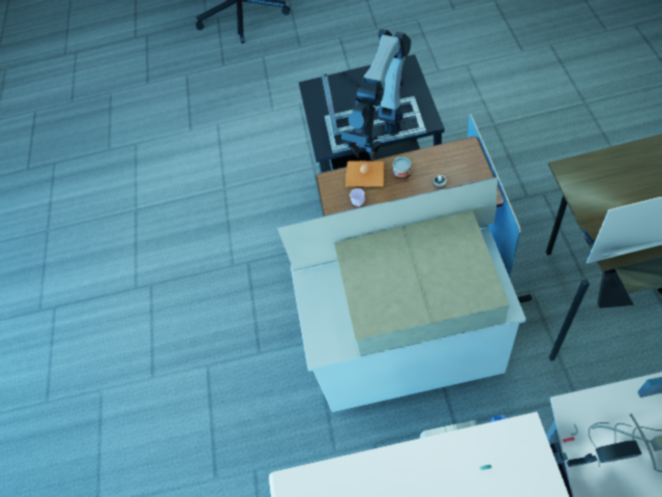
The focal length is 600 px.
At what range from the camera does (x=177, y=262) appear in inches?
120.19

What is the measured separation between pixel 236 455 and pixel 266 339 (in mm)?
522

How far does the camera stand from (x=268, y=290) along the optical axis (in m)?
2.889

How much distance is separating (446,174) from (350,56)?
1745 millimetres

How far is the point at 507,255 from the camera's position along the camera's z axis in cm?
228.9

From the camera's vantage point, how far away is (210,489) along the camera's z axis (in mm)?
2433

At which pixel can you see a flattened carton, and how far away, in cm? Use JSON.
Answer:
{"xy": [322, 232], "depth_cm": 206.0}

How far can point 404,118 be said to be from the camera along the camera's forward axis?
2.439 m

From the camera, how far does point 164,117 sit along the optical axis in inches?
143.14

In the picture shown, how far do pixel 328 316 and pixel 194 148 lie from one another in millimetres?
1755

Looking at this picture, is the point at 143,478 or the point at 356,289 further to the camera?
the point at 143,478

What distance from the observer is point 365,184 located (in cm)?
225.0

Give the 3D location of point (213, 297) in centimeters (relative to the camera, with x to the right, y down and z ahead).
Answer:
(-57.0, 23.8, 291.2)

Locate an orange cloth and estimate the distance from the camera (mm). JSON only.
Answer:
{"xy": [353, 172], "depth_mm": 2290}

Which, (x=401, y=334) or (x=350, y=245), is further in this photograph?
(x=350, y=245)

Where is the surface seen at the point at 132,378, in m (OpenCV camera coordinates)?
(-0.906, 0.594, 2.744)

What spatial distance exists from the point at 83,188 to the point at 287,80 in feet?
4.444

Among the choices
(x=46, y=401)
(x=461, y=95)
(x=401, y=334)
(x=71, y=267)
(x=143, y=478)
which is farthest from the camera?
(x=461, y=95)

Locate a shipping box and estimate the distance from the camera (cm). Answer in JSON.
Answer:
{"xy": [410, 271], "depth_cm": 200.7}

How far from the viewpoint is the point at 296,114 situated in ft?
11.455
